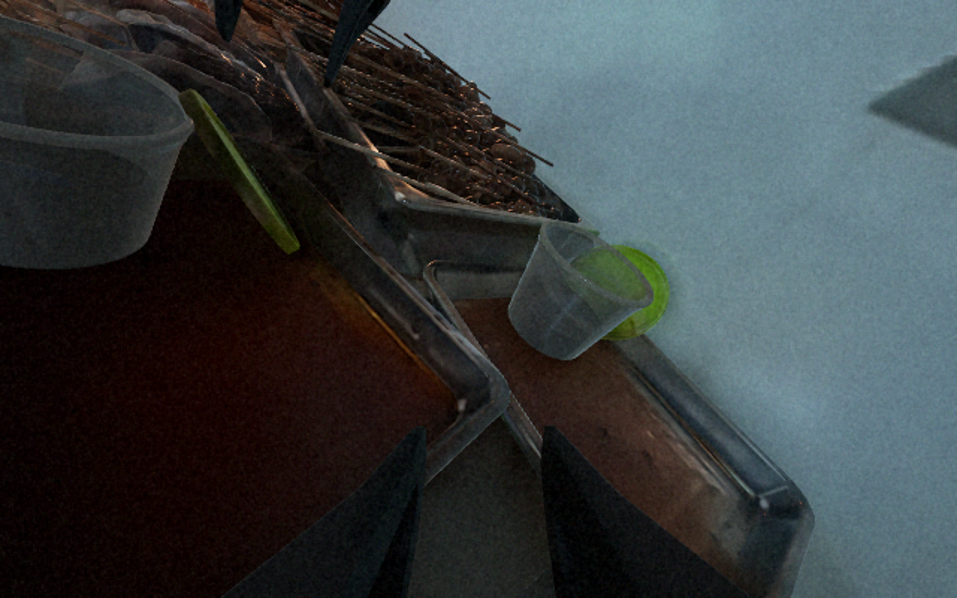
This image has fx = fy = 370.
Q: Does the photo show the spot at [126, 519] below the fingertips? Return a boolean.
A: True.
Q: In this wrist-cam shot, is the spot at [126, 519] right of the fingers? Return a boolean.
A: false
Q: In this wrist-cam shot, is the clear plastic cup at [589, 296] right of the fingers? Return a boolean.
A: true
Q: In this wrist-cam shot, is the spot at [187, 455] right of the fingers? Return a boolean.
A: false
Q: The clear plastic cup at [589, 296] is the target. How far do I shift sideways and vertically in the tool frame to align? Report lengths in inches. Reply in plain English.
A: Shift 3.8 in right and 2.1 in down.
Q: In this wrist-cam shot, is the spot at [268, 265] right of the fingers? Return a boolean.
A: false
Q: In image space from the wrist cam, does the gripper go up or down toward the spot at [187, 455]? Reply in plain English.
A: The answer is down.
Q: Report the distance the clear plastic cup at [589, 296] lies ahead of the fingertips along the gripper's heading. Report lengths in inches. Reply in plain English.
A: About 9.1 in, forward only.
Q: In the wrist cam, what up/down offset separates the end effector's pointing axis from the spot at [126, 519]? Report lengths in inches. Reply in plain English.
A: Just 2.7 in down.
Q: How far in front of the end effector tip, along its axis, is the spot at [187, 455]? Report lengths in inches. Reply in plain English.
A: Estimated 2.1 in.
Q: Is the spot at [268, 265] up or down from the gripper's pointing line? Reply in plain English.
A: Go down.
